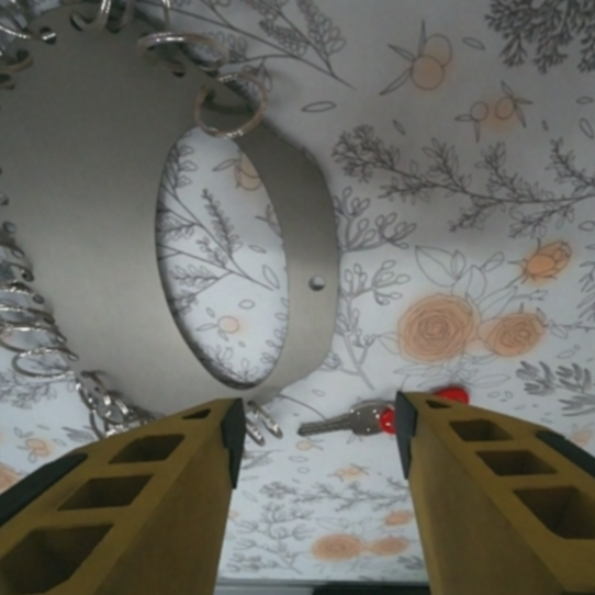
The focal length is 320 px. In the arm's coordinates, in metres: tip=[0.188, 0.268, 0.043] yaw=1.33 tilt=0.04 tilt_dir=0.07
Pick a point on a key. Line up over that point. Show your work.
Key: at (366, 419)
Spot straight below the gripper: (320, 313)
Gap right in the image ≈ 0.024 m
Gap up in the image ≈ -0.069 m
Image right, in the arm's axes = (cos(yaw), sin(yaw)) = (cos(1.33), sin(1.33)) = (0.238, 0.971)
Image up, in the arm's axes = (-sin(yaw), cos(yaw)) = (-0.971, 0.238)
Move = gap right * image right + gap up * image up = 0.024 * (0.238, 0.971) + (-0.069) * (-0.971, 0.238) = (0.073, 0.007) m
Goal = tip + move = (0.188, 0.268) + (0.073, 0.007) = (0.261, 0.275) m
Distance to move = sqrt(0.073^2 + 0.007^2) = 0.073 m
Lined up before moving (within 0.02 m)? 0.073 >= 0.02, so no
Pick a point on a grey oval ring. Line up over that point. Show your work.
Grey oval ring: at (91, 104)
Spot straight below the gripper: (320, 313)
Gap right in the image ≈ -0.069 m
Gap up in the image ≈ 0.077 m
Image right, in the arm's axes = (cos(yaw), sin(yaw)) = (cos(1.33), sin(1.33)) = (0.238, 0.971)
Image up, in the arm's axes = (-sin(yaw), cos(yaw)) = (-0.971, 0.238)
Move = gap right * image right + gap up * image up = -0.069 * (0.238, 0.971) + 0.077 * (-0.971, 0.238) = (-0.091, -0.049) m
Goal = tip + move = (0.188, 0.268) + (-0.091, -0.049) = (0.097, 0.219) m
Distance to move = sqrt((-0.091)^2 + (-0.049)^2) = 0.103 m
Lined up before moving (within 0.02 m)? 0.103 >= 0.02, so no
